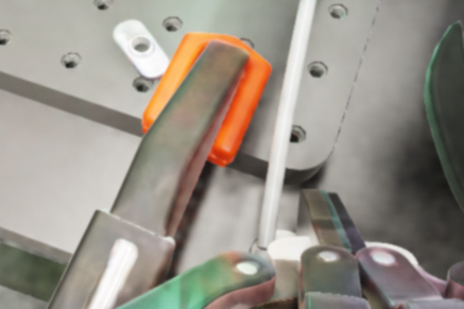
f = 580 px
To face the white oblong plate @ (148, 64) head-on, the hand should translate two inches to the left and two inches up.
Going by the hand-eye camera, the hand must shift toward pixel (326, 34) up.
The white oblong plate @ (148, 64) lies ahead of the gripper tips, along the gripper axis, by one inch.
